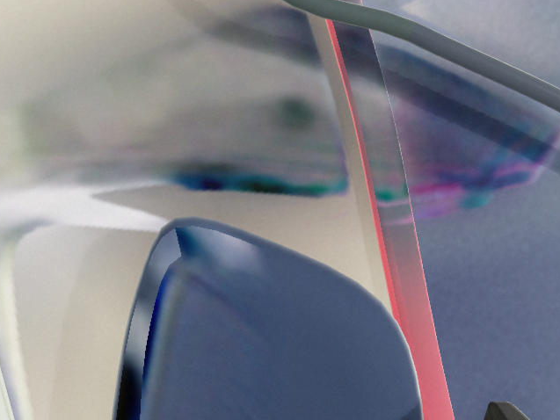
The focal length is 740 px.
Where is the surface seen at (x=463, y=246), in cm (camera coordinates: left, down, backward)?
(-3.3, 0.7, -13.5)

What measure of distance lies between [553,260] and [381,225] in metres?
0.03

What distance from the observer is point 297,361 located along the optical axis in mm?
118

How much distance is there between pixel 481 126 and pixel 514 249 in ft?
0.07

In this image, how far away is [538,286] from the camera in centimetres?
13.6

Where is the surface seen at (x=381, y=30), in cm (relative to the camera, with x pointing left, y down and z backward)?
(-1.6, -2.9, -11.9)

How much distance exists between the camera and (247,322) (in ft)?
0.38

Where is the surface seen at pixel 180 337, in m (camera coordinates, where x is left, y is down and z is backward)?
(0.016, 0.021, -0.117)

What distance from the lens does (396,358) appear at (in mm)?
120

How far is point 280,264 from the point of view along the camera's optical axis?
11.9cm

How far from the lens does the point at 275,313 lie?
4.62 inches

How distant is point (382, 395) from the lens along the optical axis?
0.12 metres

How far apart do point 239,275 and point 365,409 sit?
0.097 feet

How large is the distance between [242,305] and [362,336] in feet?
0.07

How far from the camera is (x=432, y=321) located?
0.14 m

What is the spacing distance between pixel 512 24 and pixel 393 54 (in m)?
0.02

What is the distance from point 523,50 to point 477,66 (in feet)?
0.07

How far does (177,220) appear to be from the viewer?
12.2 cm
